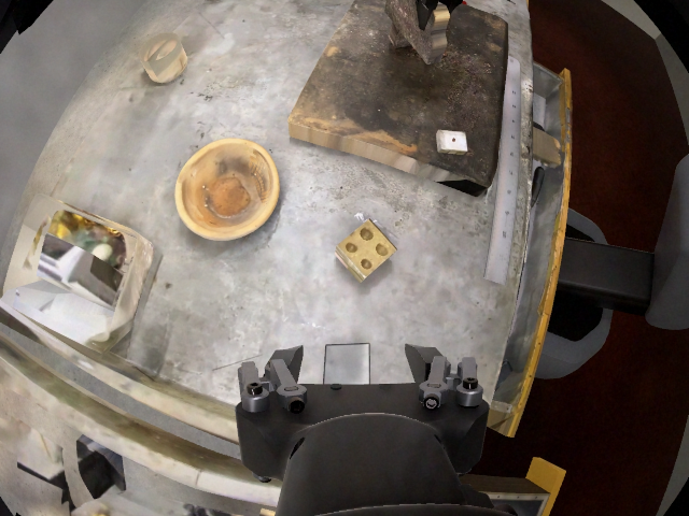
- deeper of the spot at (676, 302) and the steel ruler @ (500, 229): spot at (676, 302)
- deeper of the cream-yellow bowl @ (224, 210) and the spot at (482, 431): cream-yellow bowl @ (224, 210)
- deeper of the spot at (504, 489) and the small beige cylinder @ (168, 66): spot at (504, 489)
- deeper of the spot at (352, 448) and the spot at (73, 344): spot at (73, 344)
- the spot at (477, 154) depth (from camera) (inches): 12.6
